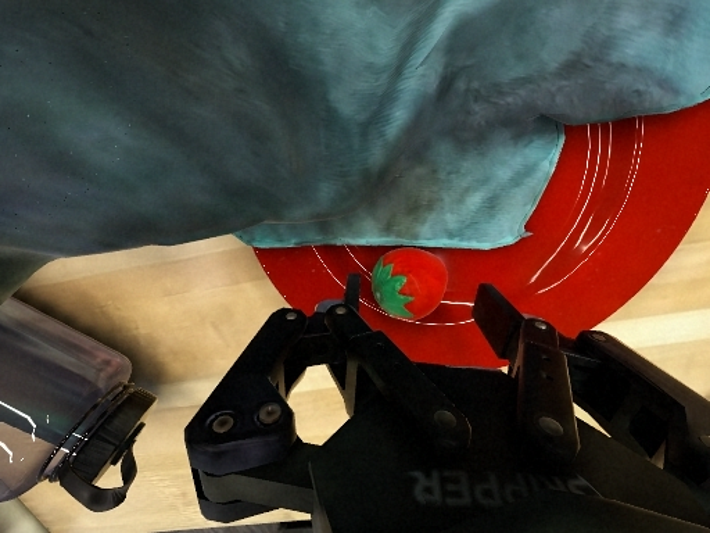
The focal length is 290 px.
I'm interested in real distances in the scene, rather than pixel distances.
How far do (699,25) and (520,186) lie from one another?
8.7 centimetres

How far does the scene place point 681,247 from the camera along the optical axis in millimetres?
192

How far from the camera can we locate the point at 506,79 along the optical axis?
0.456ft

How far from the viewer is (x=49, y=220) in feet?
0.293

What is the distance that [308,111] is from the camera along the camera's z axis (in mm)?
123

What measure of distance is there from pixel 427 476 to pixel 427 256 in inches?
4.89

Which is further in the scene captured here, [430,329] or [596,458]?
[430,329]

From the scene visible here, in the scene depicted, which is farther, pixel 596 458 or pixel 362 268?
pixel 362 268

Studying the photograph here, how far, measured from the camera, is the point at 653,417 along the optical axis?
9.3cm

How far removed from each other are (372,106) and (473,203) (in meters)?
0.087

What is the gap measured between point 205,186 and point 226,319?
0.485 feet

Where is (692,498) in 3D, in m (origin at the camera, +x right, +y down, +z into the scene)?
(0.070, 0.048, 0.061)

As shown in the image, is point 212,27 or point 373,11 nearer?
point 212,27

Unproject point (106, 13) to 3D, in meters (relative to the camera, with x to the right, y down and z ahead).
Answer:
(-0.057, -0.058, 0.067)

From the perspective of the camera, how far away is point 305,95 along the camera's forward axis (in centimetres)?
12.1

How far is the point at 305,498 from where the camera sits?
0.211ft

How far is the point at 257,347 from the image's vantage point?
91 mm
